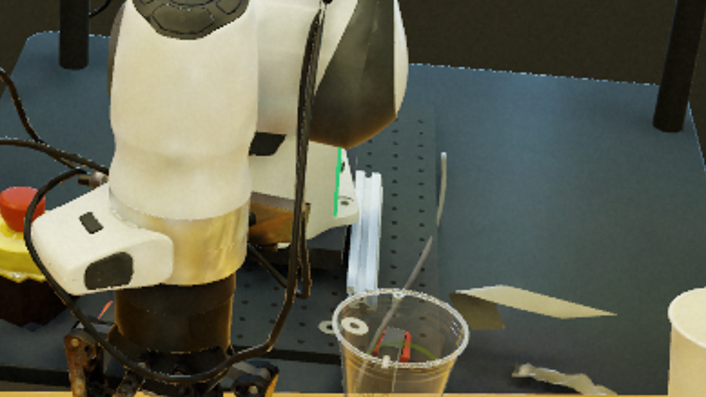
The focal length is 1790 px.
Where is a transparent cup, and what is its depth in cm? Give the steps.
Position in the image: (391, 332)
Endpoints: (343, 386), (449, 372)
Size in pixels = √((449 - 343)² + (386 - 372)²) = 107 px
Physical size ≈ 7.6 cm
Distance = focal length · physical size / size in pixels = 1790 · 7.6 / 107 = 127.1 cm
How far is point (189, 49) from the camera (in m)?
1.015
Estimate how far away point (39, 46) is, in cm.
195.4
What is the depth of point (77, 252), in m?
1.066
